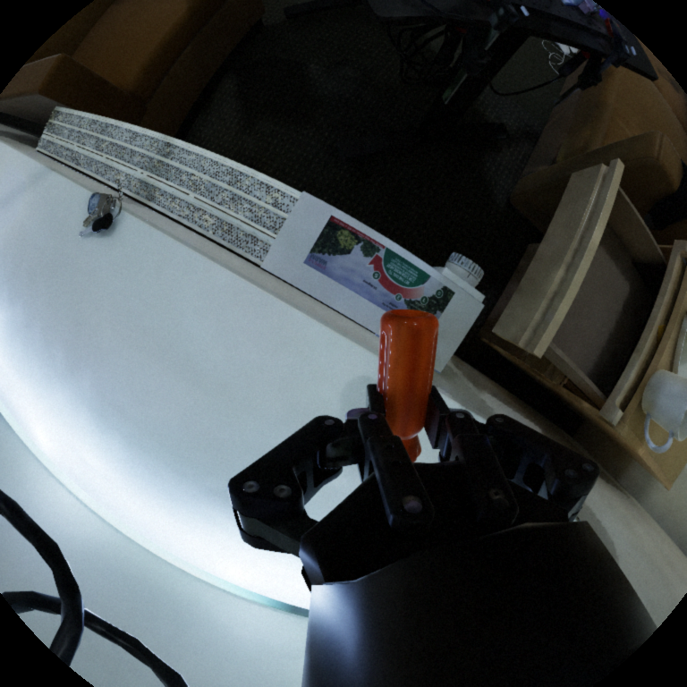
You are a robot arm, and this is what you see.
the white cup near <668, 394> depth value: 230 mm
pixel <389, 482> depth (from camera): 76 mm
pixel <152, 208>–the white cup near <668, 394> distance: 845 mm
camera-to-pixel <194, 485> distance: 286 mm
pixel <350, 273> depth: 382 mm
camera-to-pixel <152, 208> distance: 364 mm
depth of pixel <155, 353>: 243 mm
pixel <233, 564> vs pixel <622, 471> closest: Pixel <233, 564>
